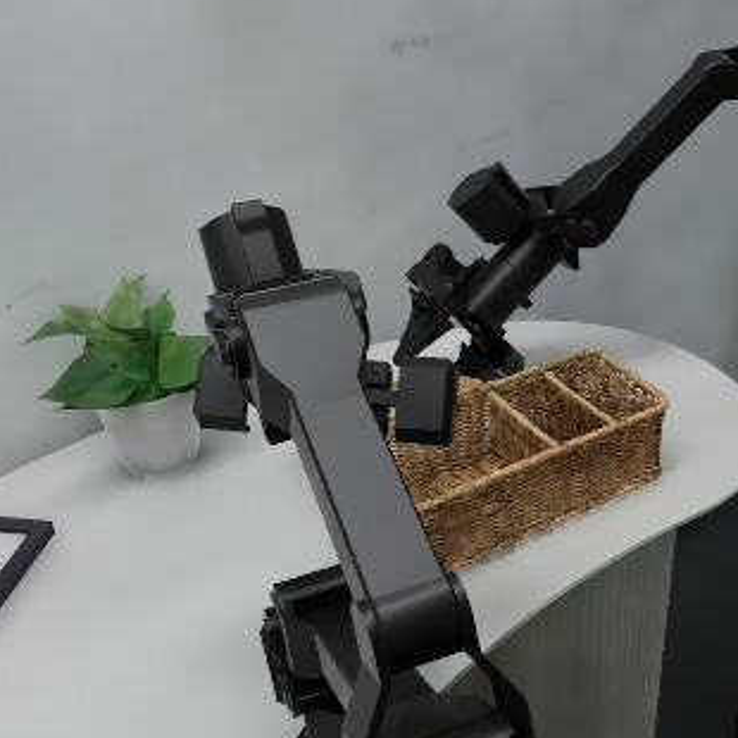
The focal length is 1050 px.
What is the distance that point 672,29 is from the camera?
1.581 m

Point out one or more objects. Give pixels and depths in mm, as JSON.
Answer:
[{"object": "green plant", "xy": [141, 427], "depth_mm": 1079}]

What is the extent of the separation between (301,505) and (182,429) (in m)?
0.151

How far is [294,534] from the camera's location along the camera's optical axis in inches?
40.37

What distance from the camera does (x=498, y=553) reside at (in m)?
0.975

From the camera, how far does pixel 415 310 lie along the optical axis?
107.3 centimetres

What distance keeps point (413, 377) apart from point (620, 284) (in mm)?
1100

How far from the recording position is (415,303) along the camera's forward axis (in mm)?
1075

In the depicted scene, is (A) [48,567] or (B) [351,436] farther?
(A) [48,567]

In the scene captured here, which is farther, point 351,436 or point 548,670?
point 548,670

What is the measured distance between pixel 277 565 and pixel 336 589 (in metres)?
0.292

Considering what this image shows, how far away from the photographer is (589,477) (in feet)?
3.260

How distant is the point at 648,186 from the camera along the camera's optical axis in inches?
66.68

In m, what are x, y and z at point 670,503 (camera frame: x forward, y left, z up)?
(1.011, -0.295, -0.132)

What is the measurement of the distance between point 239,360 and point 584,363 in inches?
23.51

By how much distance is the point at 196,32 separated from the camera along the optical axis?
1.104 metres

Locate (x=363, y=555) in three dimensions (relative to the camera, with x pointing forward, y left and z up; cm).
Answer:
(49.0, 0.2, -8.7)
